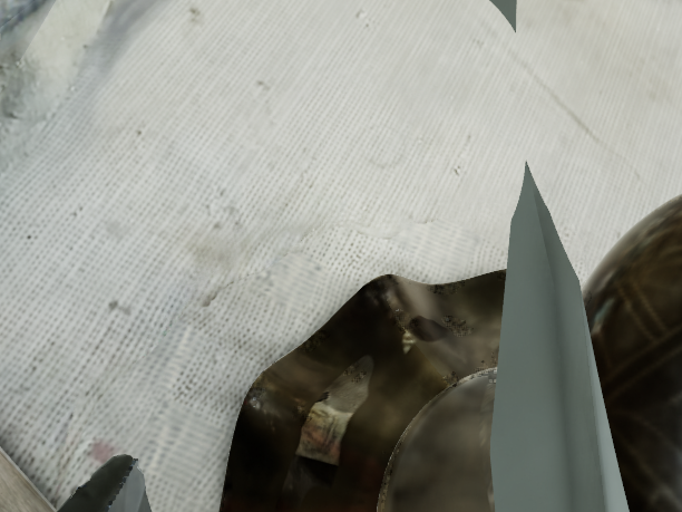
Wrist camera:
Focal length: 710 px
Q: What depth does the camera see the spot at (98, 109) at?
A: 54.9 centimetres.
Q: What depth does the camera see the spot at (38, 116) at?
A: 54.1 centimetres.
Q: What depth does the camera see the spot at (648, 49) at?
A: 65.8 centimetres.
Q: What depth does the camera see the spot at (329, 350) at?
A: 49.3 centimetres.
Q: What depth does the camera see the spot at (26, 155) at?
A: 52.7 centimetres.
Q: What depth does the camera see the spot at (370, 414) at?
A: 43.8 centimetres.
